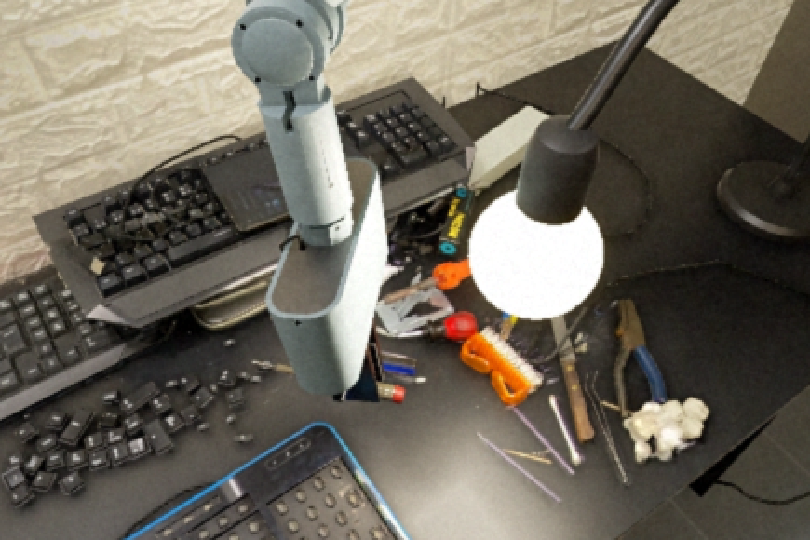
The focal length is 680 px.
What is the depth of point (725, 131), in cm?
99.1
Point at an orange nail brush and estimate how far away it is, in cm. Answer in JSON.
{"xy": [522, 380], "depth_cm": 68.0}
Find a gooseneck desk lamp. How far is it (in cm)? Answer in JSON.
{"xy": [514, 259], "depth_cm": 41.8}
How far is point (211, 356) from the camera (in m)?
0.716
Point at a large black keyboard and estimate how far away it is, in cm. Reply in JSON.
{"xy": [203, 257], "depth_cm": 69.8}
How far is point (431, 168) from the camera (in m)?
0.798
